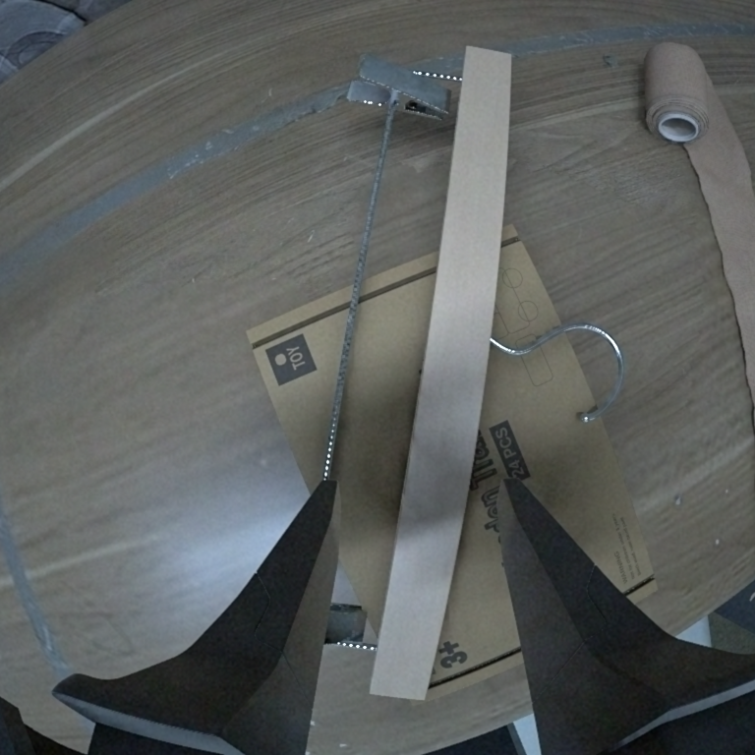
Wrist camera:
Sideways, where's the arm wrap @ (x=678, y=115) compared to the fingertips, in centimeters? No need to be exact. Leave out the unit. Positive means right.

+20

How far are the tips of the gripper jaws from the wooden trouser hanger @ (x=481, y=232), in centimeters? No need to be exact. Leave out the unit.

14

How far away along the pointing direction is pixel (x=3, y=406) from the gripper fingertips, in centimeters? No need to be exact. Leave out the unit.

14

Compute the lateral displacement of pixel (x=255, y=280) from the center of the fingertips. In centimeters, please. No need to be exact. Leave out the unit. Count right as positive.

-9

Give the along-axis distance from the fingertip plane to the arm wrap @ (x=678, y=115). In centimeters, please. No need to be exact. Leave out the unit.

24

